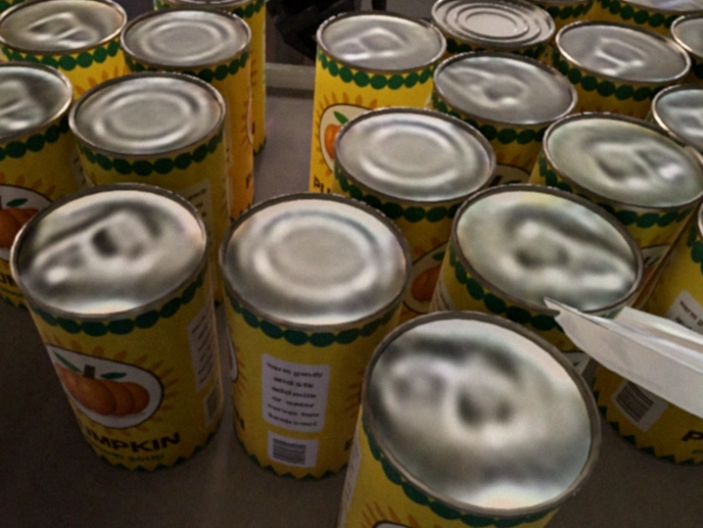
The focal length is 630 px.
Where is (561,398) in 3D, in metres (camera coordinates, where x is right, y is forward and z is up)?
(0.050, 0.153, -0.032)

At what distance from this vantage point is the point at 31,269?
0.540ft

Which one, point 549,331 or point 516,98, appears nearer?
point 549,331

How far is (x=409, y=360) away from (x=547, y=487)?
1.63 inches

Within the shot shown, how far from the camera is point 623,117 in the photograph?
242 millimetres

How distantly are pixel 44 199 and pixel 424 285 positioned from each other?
143 millimetres

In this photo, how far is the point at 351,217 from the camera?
0.192 meters

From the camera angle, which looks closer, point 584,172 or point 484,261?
point 484,261

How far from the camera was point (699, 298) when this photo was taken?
0.659ft

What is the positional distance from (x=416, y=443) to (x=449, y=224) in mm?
87

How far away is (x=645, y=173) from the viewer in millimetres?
221

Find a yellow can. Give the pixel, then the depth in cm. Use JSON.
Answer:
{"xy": [456, 466], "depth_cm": 13.7}

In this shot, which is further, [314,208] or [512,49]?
[512,49]

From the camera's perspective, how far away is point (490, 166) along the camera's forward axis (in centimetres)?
21.6

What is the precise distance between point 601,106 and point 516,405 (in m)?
0.169

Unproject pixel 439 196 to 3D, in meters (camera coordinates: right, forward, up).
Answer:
(0.027, 0.203, 0.021)

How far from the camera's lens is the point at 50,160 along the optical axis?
8.58 inches

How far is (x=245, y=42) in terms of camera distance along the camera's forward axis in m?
0.264
